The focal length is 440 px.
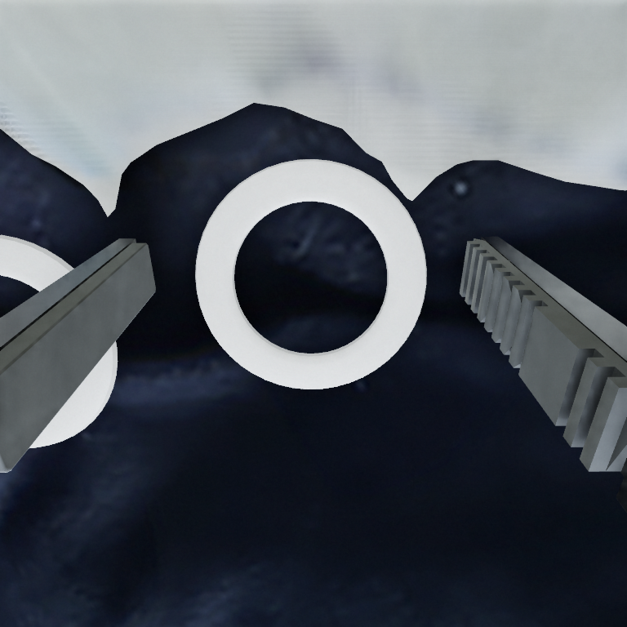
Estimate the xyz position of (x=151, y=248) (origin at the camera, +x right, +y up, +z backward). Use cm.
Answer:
(-4.1, 1.6, -11.1)

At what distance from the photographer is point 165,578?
0.429 ft

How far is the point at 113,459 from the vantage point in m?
0.12

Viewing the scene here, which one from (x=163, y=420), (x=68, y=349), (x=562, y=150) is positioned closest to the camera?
(x=68, y=349)

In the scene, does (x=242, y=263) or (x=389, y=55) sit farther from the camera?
(x=242, y=263)

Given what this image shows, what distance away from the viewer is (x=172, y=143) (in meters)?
0.10

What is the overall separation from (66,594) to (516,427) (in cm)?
14.0

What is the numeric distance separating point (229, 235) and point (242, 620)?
112 mm

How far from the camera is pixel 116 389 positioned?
11.8 centimetres

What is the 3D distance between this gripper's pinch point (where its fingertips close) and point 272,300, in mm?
20

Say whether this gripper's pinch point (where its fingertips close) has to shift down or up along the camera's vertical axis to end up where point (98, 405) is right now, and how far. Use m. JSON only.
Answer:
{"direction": "down", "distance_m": 0.034}

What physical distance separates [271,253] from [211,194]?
2.0 centimetres

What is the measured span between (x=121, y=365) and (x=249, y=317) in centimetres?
3.7

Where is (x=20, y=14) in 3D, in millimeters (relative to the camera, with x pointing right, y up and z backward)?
(-48, 49, -73)

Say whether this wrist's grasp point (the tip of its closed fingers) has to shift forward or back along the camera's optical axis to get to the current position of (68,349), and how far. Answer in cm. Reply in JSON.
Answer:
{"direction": "back", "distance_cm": 3.3}

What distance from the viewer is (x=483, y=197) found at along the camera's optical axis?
0.11 meters

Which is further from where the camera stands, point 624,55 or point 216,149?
point 216,149

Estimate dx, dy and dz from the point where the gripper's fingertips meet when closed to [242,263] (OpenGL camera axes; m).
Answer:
(-0.017, 0.002, -0.014)

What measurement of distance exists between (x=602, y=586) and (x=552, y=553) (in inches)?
0.64

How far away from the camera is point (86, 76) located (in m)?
0.08

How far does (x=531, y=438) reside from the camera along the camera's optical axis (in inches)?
4.65

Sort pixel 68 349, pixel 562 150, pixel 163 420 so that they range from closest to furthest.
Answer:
1. pixel 68 349
2. pixel 562 150
3. pixel 163 420

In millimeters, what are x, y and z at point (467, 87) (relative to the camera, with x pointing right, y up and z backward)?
(29, 43, -84)

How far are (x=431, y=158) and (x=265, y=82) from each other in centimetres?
3.8

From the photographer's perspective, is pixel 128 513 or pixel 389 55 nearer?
pixel 389 55

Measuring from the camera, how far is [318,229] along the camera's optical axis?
0.361ft

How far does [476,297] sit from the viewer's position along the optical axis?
0.289ft
